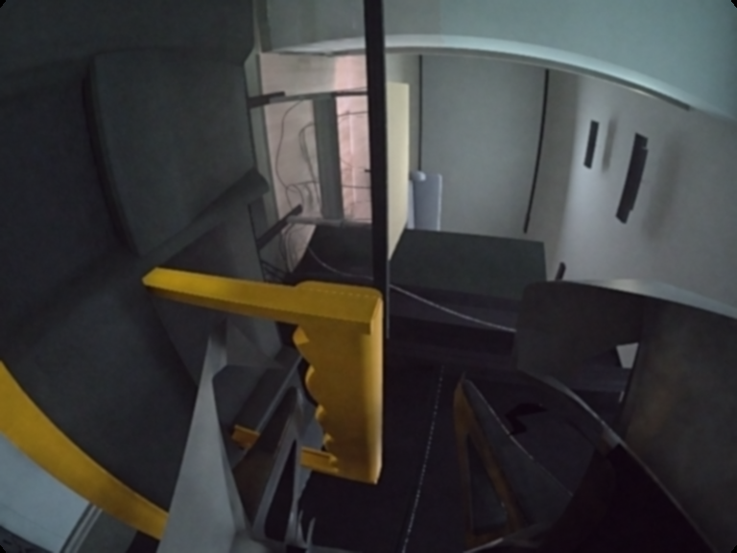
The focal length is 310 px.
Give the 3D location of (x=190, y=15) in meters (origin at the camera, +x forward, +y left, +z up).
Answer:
(0.070, 0.062, 0.091)

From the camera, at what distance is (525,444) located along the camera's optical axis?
107.2cm

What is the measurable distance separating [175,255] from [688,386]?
0.142m

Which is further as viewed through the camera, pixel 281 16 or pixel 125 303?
pixel 281 16

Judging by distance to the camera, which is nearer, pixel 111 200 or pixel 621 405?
pixel 621 405

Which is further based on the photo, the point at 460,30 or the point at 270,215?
the point at 270,215

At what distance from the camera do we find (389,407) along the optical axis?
1.286 metres

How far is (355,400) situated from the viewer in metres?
0.088

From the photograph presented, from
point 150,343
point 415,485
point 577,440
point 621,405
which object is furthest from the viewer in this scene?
point 577,440

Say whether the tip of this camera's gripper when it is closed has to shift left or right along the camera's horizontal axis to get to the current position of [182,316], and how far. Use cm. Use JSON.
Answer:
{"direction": "left", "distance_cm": 8.5}

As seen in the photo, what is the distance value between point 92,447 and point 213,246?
10.1 centimetres

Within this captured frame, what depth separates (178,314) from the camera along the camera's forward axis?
4.58 inches

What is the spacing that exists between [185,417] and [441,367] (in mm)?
1208

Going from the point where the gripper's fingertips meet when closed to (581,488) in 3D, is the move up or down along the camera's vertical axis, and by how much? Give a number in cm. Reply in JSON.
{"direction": "up", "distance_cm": 3.0}

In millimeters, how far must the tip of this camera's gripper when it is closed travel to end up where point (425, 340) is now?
1491

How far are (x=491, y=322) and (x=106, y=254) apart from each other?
1694 mm

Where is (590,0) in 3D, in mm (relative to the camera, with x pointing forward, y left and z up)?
(739, -976, 1212)

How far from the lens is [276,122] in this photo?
5.364ft

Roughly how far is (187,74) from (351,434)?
0.466ft

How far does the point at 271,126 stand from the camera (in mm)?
1590

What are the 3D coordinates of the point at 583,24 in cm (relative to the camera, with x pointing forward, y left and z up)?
(83.1, -95.3, 111.4)

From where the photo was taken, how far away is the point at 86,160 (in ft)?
0.197

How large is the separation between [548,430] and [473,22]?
5.943 ft

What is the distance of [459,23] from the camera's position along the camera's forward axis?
1.034 meters

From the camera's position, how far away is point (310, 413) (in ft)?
0.793

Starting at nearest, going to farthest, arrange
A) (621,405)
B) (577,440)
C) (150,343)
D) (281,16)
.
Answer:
1. (621,405)
2. (150,343)
3. (577,440)
4. (281,16)

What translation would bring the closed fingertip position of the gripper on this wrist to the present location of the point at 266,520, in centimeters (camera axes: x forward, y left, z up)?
(-2.9, 4.2, -4.4)
